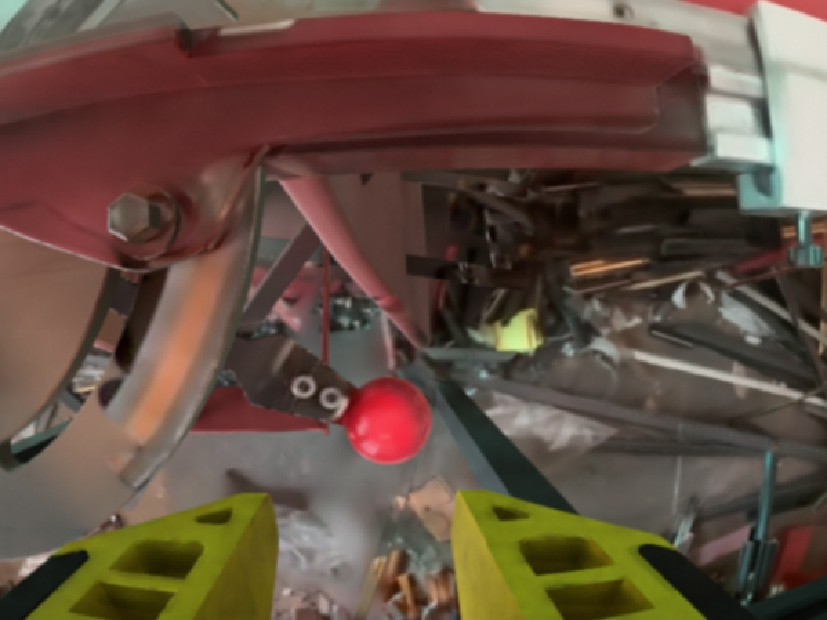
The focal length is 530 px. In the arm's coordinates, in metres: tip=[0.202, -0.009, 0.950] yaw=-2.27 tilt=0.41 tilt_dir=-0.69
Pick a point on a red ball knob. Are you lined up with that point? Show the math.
Red ball knob: at (392, 437)
Going straight down, the gripper lands at: (372, 317)
Gap right in the image ≈ 0.009 m
Gap up in the image ≈ -0.022 m
Image right, in the arm's axes = (cos(yaw), sin(yaw)) = (cos(-2.27), sin(-2.27)) = (-0.644, -0.765)
Image up, in the arm's axes = (-sin(yaw), cos(yaw)) = (0.765, -0.644)
Move = gap right · image right + gap up · image up = 0.009 · (-0.644, -0.765) + (-0.022) · (0.765, -0.644) = (-0.023, 0.007) m
Target = tip + move = (0.202, -0.009) + (-0.023, 0.007) = (0.179, -0.002) m
Length of the move = √((-0.023)² + 0.007²) = 0.024 m
Lined up (within 0.02 m)? 0.024 ≥ 0.02, so no
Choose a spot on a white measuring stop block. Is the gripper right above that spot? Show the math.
White measuring stop block: at (791, 40)
Going straight down, the gripper lands at: (372, 317)
Gap right in the image ≈ 0.182 m
Gap up in the image ≈ 0.149 m
Image right, in the arm's axes = (cos(yaw), sin(yaw)) = (cos(-2.27), sin(-2.27)) = (-0.644, -0.765)
Image up, in the arm's axes = (-sin(yaw), cos(yaw)) = (0.765, -0.644)
Move = gap right · image right + gap up · image up = 0.182 · (-0.644, -0.765) + 0.149 · (0.765, -0.644) = (-0.003, -0.235) m
Target = tip + move = (0.202, -0.009) + (-0.003, -0.235) = (0.199, -0.244) m
Length of the move = √((-0.003)² + (-0.235)²) = 0.235 m
Lined up (within 0.02 m)? 0.235 ≥ 0.02, so no
